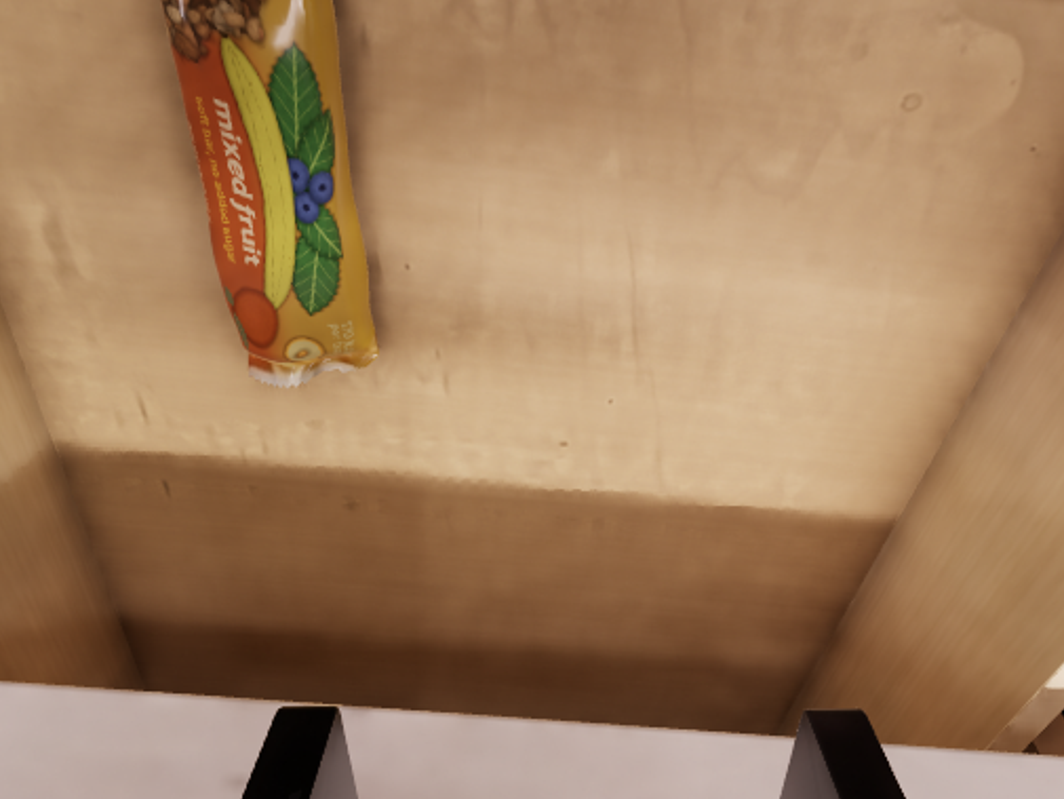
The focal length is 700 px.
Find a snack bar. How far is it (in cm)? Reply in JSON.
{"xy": [264, 148], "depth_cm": 18.1}
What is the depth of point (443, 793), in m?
0.159
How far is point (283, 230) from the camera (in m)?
0.193
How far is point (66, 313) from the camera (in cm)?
23.9
